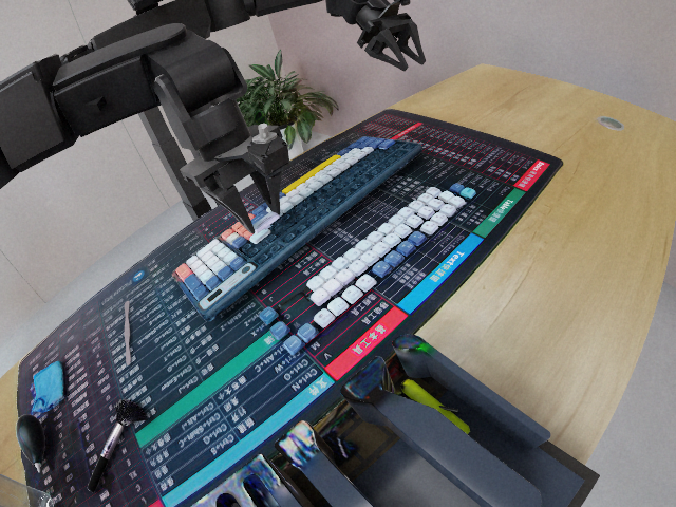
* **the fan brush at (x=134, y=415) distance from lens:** 0.290 m
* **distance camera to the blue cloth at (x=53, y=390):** 0.326 m
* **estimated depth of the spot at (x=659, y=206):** 0.337 m
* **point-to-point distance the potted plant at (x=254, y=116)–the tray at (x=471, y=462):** 2.167 m
